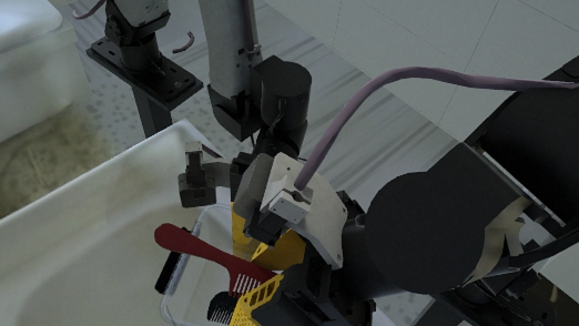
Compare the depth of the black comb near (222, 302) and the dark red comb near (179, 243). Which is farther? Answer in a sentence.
The black comb lies farther out.
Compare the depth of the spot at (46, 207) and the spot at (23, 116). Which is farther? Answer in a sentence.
The spot at (23, 116) lies farther out.
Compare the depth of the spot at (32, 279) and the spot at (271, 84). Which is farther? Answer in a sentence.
The spot at (32, 279) lies farther out.
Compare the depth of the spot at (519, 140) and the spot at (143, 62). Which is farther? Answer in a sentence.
The spot at (143, 62) lies farther out.
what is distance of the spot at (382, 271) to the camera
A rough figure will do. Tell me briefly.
Roughly 9 inches from the viewpoint.
